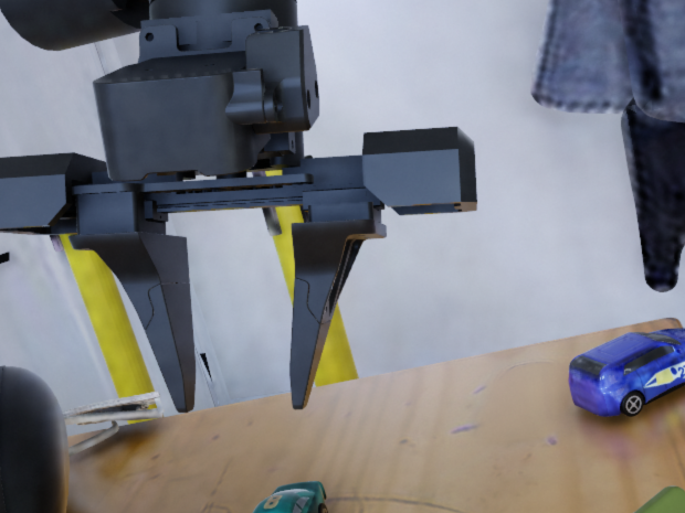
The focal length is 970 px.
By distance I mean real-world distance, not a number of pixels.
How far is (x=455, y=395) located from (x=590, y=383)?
0.09m

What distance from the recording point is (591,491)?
14.04 inches

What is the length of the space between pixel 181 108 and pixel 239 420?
263mm

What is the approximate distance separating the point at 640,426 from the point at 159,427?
0.27m

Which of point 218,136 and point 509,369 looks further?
point 509,369

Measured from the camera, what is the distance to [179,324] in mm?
376

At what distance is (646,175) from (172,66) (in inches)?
79.81

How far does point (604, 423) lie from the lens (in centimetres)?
40.5

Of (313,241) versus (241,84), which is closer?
(241,84)

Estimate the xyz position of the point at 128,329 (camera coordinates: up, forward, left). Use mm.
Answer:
(-125, 1664, 368)

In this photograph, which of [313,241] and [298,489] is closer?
[313,241]

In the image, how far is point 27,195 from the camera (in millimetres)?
354

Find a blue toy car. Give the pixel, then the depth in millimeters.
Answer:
(632,359), 405 millimeters

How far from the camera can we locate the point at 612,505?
34.4 centimetres

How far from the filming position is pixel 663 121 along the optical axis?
2.15 meters

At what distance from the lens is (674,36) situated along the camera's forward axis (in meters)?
1.98

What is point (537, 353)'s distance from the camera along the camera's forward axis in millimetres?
496

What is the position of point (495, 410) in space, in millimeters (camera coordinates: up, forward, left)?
(-71, 445, -70)
